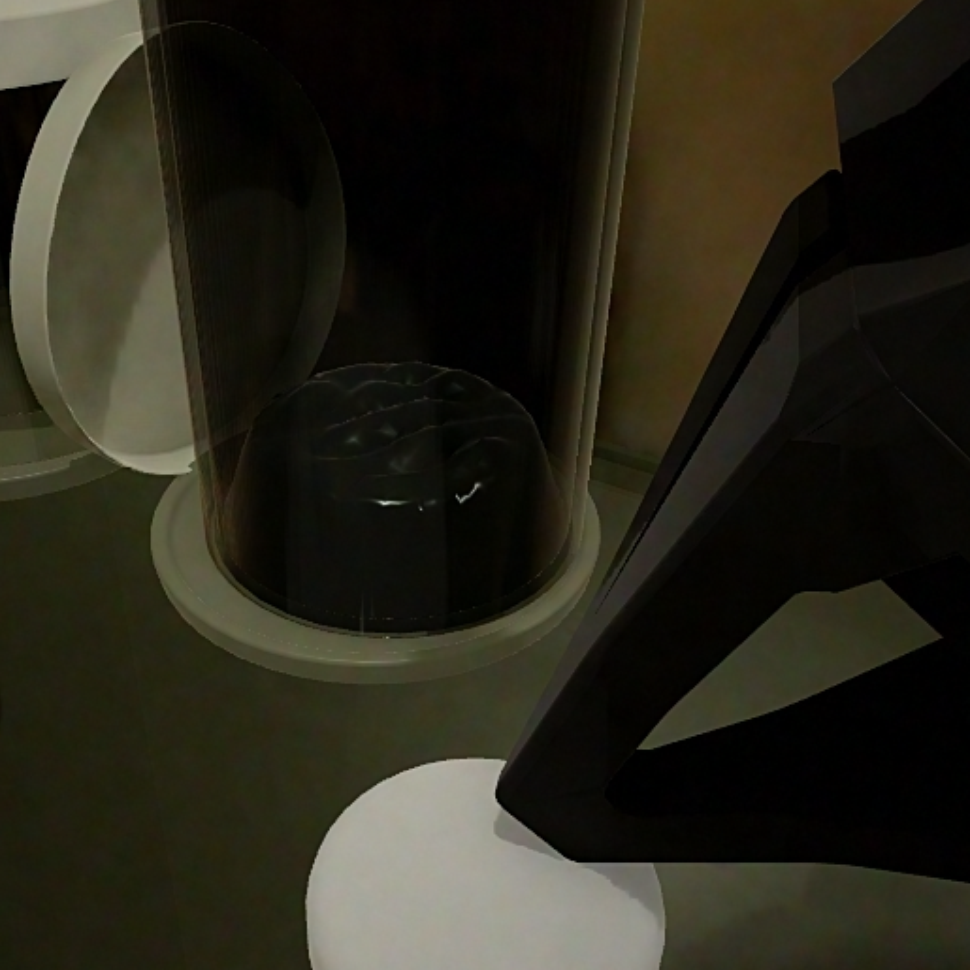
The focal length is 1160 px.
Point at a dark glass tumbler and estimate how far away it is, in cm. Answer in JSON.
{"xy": [454, 172], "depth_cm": 14.8}
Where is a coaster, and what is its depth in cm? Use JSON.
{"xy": [202, 586], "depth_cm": 20.4}
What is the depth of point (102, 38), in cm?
20.1
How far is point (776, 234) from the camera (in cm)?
11.3
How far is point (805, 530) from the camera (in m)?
0.089
